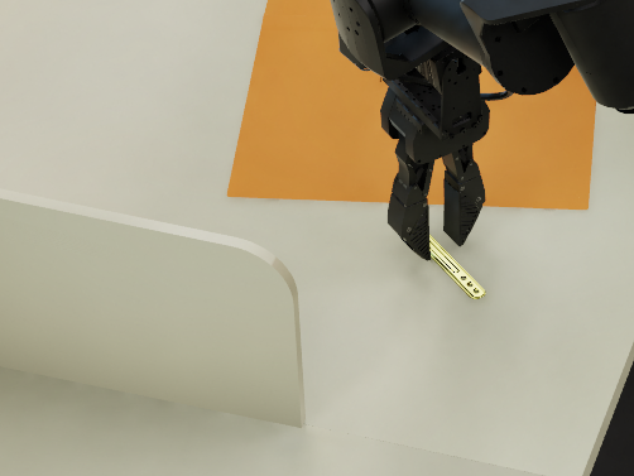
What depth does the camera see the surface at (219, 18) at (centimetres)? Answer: 303 centimeters
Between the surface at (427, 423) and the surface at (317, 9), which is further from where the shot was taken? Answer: the surface at (317, 9)
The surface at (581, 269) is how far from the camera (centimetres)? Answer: 273 centimeters
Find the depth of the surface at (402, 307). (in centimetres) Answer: 270 centimeters
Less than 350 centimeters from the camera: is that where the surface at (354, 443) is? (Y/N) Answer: Y
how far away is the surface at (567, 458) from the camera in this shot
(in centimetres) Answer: 256 centimeters
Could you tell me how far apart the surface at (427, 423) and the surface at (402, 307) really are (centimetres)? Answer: 15 centimeters
